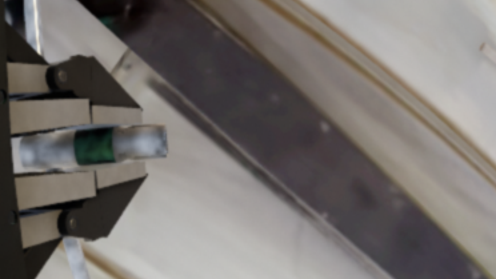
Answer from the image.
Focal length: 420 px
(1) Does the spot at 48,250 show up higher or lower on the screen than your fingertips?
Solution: Lower.
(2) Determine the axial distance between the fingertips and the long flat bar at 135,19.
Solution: Approximately 0.055 meters.
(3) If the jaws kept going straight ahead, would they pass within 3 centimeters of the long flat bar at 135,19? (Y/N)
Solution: N.
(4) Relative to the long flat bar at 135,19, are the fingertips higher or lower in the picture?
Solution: Lower.
